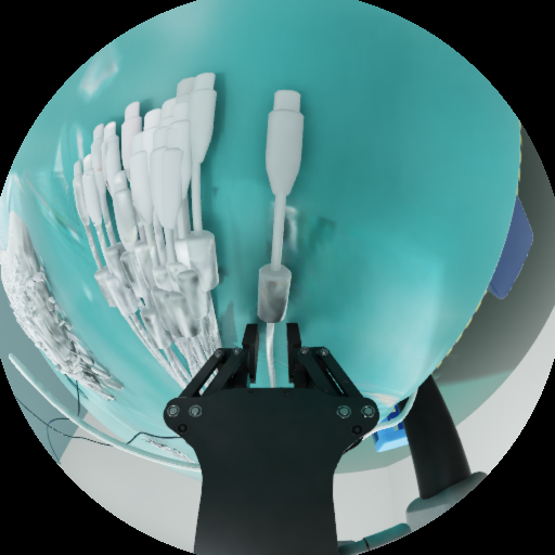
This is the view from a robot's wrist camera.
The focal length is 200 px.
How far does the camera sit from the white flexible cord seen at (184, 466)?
Estimated at 0.115 metres.

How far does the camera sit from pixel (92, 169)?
Estimated at 0.075 metres.

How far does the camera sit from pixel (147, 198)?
Estimated at 0.081 metres.

